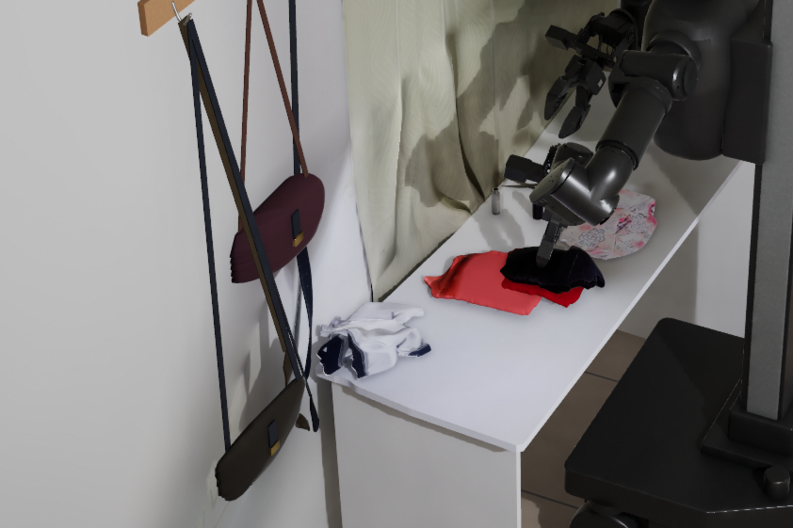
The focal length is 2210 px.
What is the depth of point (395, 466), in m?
4.38
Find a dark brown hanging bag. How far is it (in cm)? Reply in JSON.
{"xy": [251, 463], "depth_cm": 404.4}
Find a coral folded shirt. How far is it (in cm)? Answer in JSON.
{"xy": [468, 282], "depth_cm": 449.2}
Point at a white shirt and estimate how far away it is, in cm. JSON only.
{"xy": [374, 349], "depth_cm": 432.0}
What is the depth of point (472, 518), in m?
4.35
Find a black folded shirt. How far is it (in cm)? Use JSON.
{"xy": [519, 267], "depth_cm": 449.0}
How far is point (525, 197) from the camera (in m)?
4.78
